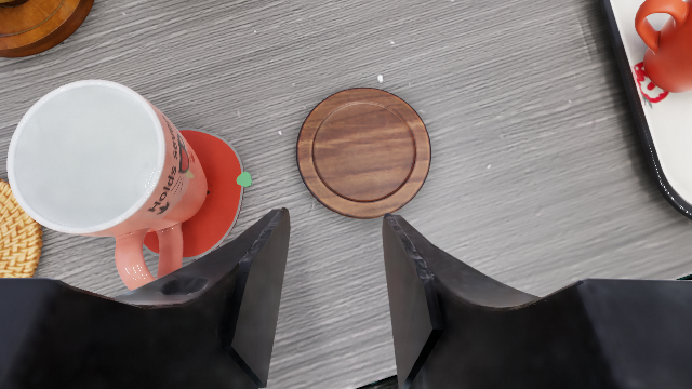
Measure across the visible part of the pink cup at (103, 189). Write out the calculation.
Real span ≈ 6.3 cm
Edge pixels: (72, 233), (161, 111)
Span in pixels = √((161 − 72)² + (233 − 111)²) = 151 px
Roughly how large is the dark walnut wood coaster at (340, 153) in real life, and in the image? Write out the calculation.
Real span ≈ 9.0 cm
Edge pixels: (296, 153), (431, 153)
Span in pixels = 431 − 296 = 135 px
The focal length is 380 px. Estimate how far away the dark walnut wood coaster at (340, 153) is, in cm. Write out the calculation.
Depth = focal length × real span ÷ span in pixels = 380 × 9.0 ÷ 135 = 25.3 cm
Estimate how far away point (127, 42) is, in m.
0.274
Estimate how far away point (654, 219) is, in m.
0.256
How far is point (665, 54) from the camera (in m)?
0.242
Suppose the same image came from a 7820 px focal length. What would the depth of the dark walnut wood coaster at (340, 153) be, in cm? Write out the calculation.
Depth = focal length × real span ÷ span in pixels = 7820 × 9.0 ÷ 135 = 521.3 cm
